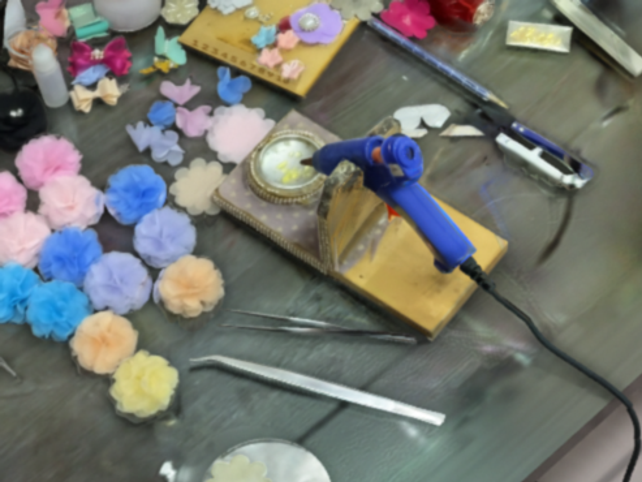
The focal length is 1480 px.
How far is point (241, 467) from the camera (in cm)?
105.7
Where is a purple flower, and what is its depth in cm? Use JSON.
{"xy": [313, 17], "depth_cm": 126.2}
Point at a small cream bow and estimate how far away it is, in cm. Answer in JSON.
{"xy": [108, 95], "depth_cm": 122.6}
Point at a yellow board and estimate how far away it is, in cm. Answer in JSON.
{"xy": [229, 35], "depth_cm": 126.1}
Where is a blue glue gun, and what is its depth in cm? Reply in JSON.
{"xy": [392, 166], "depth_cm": 104.2}
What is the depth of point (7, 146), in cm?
119.0
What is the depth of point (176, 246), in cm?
114.4
